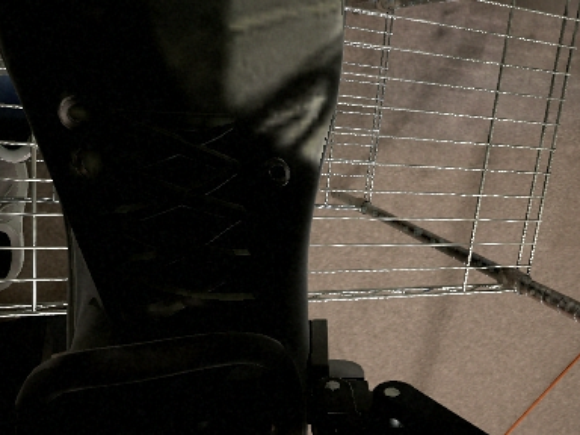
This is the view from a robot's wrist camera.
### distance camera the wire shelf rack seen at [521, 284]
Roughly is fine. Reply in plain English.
Measured from the camera, the wire shelf rack seen at [521, 284] is 69 centimeters away.

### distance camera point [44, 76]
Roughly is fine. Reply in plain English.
Measured from the camera, point [44, 76] is 14 centimeters away.

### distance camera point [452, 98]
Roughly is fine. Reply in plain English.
Measured from the camera, point [452, 98] is 128 centimeters away.

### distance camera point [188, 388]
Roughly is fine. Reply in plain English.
Measured from the camera, point [188, 388] is 17 centimeters away.

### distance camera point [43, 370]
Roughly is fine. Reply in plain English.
Measured from the camera, point [43, 370] is 12 centimeters away.

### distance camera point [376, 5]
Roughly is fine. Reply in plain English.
Measured from the camera, point [376, 5] is 103 centimeters away.

